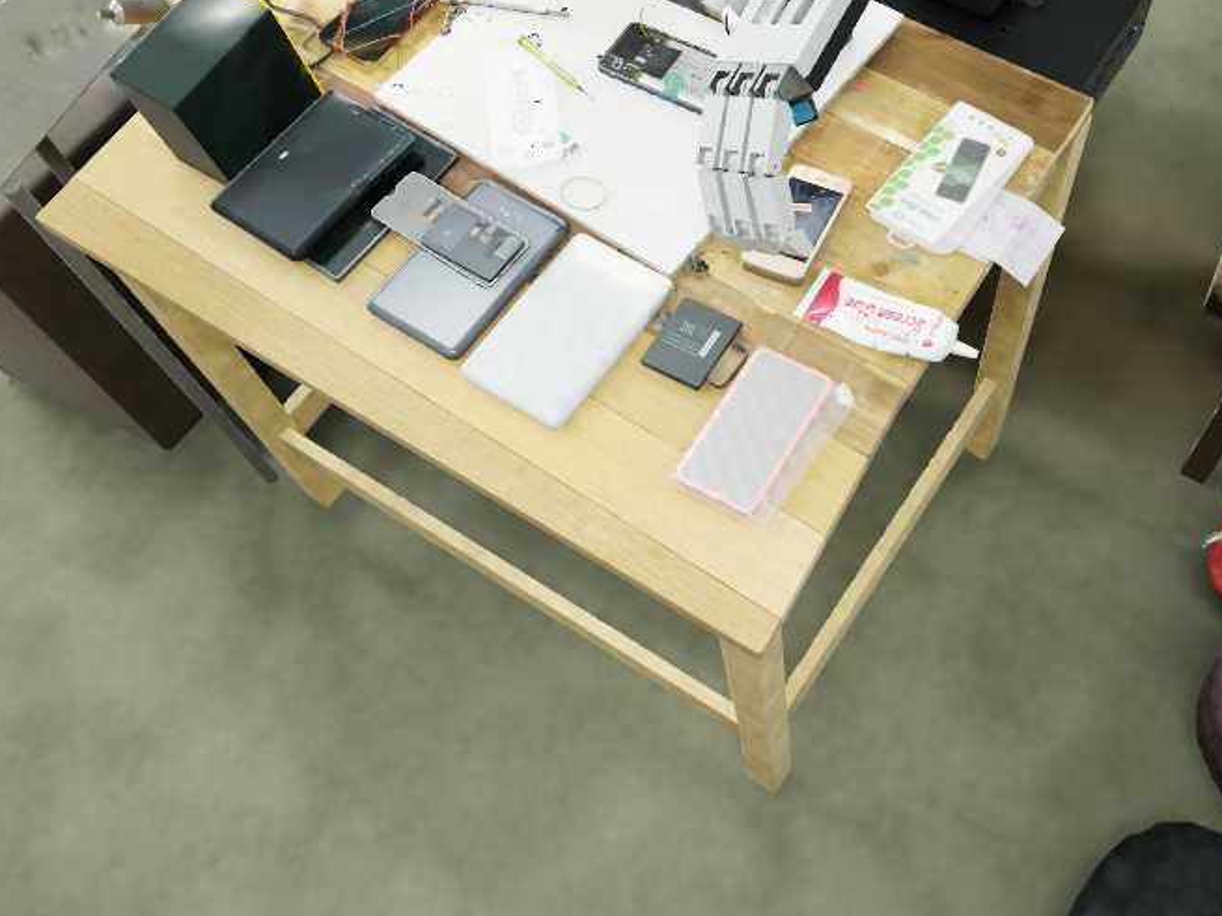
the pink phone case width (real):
0.3 ft
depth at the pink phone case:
3.7 ft
